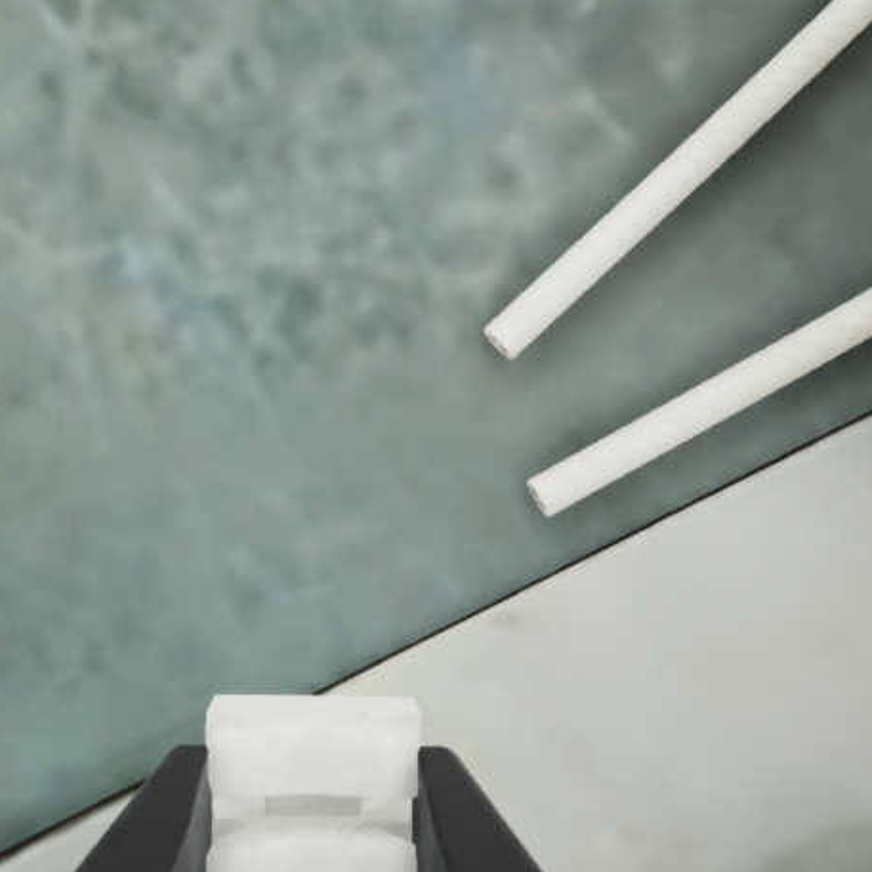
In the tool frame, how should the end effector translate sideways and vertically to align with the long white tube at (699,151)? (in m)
0.052 meters to the right and 0.036 meters up
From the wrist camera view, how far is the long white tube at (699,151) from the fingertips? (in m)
approx. 0.108 meters
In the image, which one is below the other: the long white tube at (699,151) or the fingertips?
the fingertips
